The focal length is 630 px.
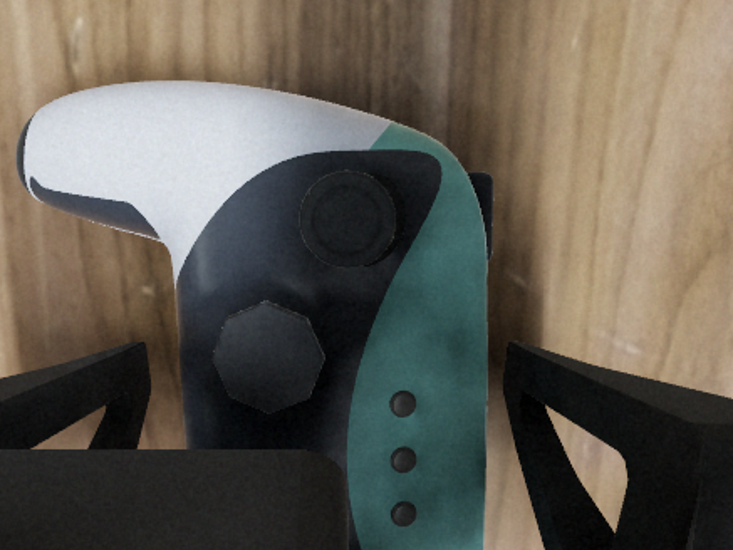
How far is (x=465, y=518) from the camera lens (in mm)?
135

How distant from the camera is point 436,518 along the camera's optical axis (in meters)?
0.133

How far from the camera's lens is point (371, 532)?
131mm

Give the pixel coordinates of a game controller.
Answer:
[327, 284]

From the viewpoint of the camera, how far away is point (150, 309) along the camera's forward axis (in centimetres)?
16.8

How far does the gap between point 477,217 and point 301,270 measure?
0.118ft

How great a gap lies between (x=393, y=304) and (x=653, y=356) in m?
0.093

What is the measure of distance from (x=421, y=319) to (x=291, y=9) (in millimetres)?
88

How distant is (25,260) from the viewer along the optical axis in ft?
0.538

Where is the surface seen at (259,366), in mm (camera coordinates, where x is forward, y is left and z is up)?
(114, 20, -17)

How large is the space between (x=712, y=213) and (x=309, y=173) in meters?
0.117

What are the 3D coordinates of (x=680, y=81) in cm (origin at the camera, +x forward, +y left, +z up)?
(16.8, -8.1, 5.0)

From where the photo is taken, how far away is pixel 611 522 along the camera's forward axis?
7.29 inches

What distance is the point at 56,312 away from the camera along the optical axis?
0.166 m

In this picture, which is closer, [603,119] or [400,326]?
[400,326]

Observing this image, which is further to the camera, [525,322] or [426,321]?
[525,322]

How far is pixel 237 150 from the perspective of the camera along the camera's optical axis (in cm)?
11.8

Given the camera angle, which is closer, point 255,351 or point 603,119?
point 255,351
